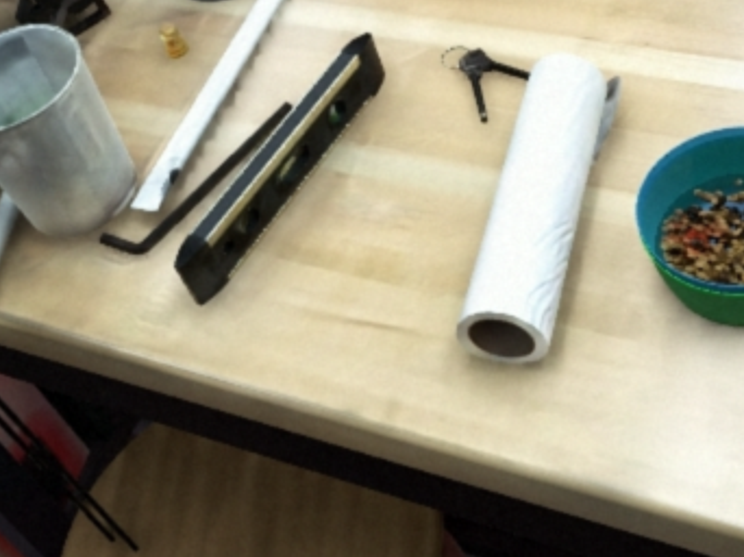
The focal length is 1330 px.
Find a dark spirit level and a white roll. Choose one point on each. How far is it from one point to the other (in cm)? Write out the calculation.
Dark spirit level: at (344, 83), depth ~ 91.8 cm
White roll: at (568, 140), depth ~ 82.1 cm
Offset in the image plane ~ 15.4 cm
Depth offset = 91.8 - 82.1 = 9.7 cm
Total distance = sqrt(offset in the image plane**2 + depth offset**2) = sqrt(15.4**2 + 9.7**2) = 18.2 cm
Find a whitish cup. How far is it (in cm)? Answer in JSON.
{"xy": [51, 168], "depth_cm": 86.7}
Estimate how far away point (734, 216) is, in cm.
78.7
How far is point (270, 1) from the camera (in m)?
1.030
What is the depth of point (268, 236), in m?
0.887
